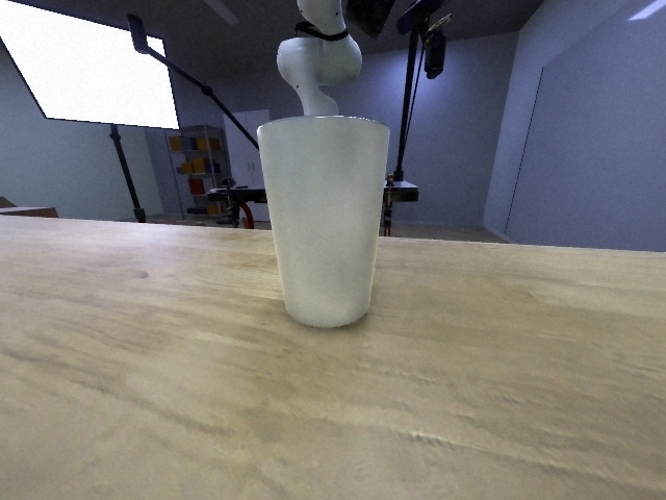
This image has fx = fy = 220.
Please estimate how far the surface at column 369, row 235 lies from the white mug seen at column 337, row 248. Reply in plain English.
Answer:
A string stretched from the surface at column 369, row 235 to the white mug seen at column 337, row 248 would measure 2.4 cm.
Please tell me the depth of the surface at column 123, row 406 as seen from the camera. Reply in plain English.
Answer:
The surface at column 123, row 406 is at a depth of 10.2 cm.
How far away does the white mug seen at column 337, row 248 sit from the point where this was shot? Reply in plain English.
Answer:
Relative to the camera, the white mug seen at column 337, row 248 sits at a depth of 12.9 cm.
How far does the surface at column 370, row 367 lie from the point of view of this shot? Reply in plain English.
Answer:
From the viewpoint of this photo, the surface at column 370, row 367 is 12.1 cm away.
